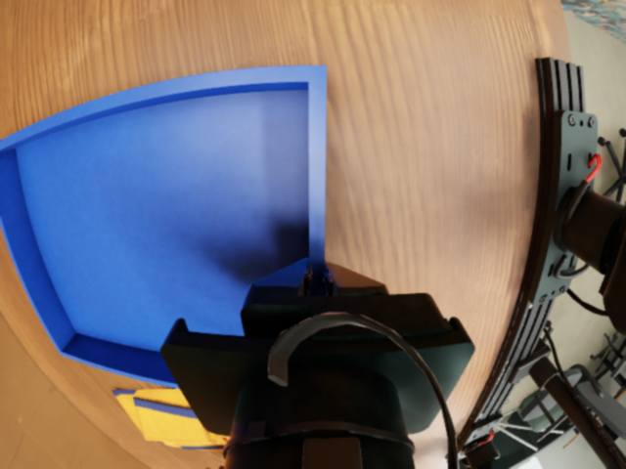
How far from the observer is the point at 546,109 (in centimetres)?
16.6

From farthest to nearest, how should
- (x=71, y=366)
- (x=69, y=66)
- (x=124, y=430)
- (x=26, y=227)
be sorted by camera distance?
(x=124, y=430), (x=71, y=366), (x=26, y=227), (x=69, y=66)

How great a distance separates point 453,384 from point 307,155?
0.138m

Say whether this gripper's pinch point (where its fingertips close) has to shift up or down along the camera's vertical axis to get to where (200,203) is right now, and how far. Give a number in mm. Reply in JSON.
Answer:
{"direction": "up", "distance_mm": 41}

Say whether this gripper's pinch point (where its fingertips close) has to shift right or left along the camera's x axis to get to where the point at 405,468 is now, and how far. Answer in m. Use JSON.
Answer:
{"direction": "right", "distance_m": 0.021}

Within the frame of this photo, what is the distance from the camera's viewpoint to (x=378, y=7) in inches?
5.55

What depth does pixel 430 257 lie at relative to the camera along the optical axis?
22.2cm

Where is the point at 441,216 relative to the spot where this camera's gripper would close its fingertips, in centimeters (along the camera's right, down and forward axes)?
(10.3, -3.6, 3.2)

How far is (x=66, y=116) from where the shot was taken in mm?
108

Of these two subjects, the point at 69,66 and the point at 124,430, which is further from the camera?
the point at 124,430

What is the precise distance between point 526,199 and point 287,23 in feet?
0.832

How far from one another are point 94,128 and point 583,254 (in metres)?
0.397

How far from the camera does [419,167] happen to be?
0.624ft

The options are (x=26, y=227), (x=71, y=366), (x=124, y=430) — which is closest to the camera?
(x=26, y=227)

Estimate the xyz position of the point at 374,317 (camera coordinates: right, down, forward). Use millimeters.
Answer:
(19, 26, 84)

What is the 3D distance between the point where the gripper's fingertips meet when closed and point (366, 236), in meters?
0.055

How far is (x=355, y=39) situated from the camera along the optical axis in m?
0.151

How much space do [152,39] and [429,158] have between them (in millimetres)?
222

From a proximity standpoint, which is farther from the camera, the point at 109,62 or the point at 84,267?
the point at 84,267

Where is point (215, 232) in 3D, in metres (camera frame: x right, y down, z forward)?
(-0.065, -0.002, 0.177)

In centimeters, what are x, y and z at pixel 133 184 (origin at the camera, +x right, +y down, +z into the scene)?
(-12.5, -3.5, 16.2)

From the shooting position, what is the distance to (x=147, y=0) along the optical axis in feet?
0.400

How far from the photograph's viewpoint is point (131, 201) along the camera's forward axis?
16.7cm

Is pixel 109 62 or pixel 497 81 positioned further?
pixel 497 81

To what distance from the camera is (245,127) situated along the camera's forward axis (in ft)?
0.492

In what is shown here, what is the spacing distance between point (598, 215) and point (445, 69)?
0.170 metres

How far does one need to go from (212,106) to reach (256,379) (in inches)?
5.71
